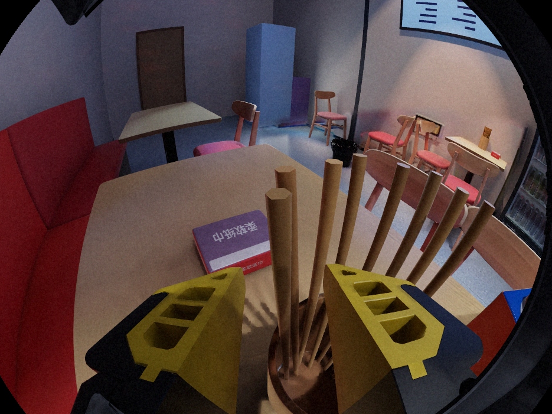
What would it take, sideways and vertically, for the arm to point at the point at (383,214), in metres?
0.052 m to the right, 0.018 m up
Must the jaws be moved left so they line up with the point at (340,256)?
No
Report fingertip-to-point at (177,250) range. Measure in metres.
0.312 m
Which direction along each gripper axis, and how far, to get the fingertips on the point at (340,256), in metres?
0.033 m to the right, 0.010 m down, 0.025 m forward
